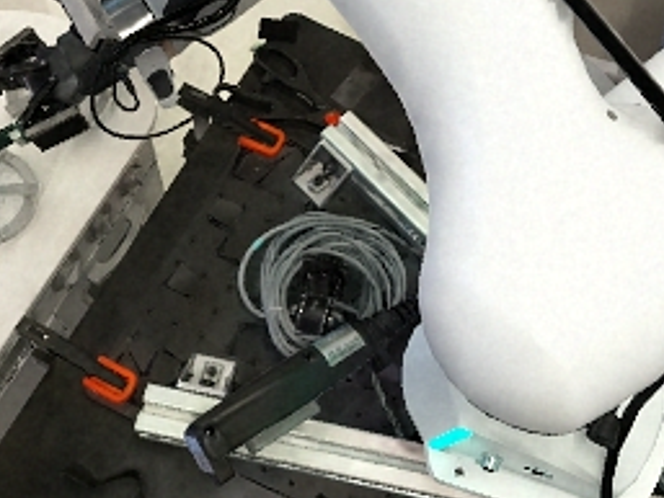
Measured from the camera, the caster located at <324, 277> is 74.8cm away.
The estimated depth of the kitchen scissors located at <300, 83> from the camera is 86.6cm.
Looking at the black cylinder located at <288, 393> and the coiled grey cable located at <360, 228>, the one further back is the coiled grey cable.
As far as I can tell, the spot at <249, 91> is 85.7cm from the camera.
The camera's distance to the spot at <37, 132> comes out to 92.3cm.
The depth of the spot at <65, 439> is 73.1cm.
